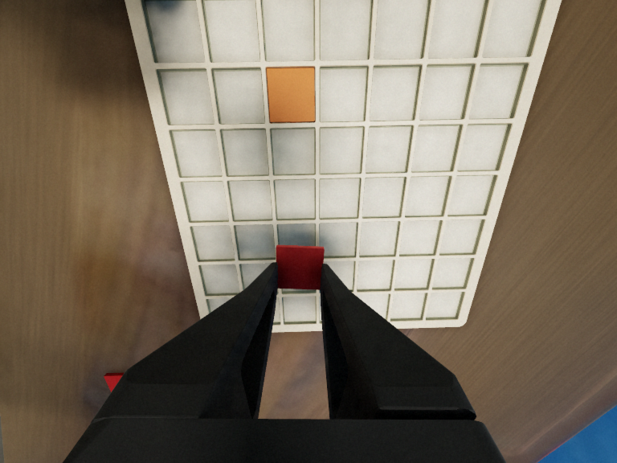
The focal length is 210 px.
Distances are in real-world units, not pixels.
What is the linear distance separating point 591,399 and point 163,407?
400mm

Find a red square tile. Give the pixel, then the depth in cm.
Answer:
(302,260), 11.2 cm

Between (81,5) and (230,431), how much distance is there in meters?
0.20

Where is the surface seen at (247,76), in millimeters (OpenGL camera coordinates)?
(-34, 86, -115)

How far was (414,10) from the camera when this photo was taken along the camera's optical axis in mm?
106

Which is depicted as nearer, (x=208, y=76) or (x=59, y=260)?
(x=208, y=76)

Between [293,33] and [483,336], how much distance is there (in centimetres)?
27.0

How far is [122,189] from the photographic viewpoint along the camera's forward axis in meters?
0.14

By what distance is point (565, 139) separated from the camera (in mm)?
133

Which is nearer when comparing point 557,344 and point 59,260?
point 59,260

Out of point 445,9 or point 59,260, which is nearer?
point 445,9

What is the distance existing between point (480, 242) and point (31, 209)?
1.024ft

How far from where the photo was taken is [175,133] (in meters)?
0.12

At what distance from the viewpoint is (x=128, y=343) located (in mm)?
182

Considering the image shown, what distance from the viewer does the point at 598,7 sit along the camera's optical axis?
4.37 inches

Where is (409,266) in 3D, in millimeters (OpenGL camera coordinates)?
(76, -26, -156)

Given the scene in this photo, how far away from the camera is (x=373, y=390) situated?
1.57 inches

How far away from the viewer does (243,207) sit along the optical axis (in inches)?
5.47

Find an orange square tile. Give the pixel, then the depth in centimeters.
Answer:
(283,86), 11.4 centimeters
